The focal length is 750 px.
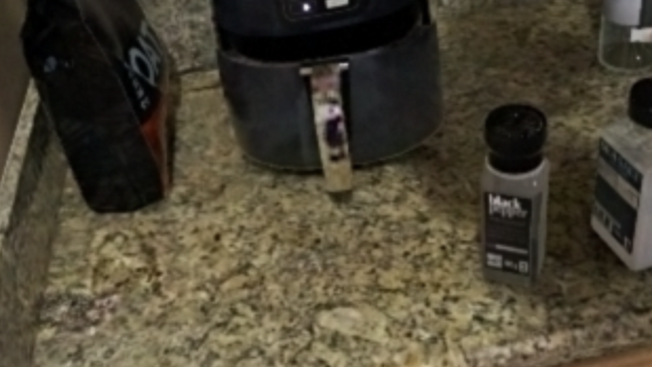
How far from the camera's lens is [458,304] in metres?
0.716

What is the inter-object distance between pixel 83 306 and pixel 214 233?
15.9 cm

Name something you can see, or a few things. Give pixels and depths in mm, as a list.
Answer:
- spice grinder (505,245): 695 mm

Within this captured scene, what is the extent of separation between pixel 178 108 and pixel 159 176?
0.705 feet

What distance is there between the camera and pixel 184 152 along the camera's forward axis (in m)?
0.970

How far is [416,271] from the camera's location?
0.756m

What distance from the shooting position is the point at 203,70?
3.692 ft

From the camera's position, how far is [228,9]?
824 millimetres

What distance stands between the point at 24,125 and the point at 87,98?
0.107 meters

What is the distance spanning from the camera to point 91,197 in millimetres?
871

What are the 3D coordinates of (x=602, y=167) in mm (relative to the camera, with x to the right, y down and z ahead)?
(255, -15, 709)

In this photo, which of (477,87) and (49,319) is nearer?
(49,319)

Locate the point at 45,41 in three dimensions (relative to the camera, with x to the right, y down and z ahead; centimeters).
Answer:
(-29.5, -14.9, 77.5)

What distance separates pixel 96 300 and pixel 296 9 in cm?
37.1

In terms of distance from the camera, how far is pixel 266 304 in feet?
2.453

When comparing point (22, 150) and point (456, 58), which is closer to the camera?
point (22, 150)

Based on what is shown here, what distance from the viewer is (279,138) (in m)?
0.834
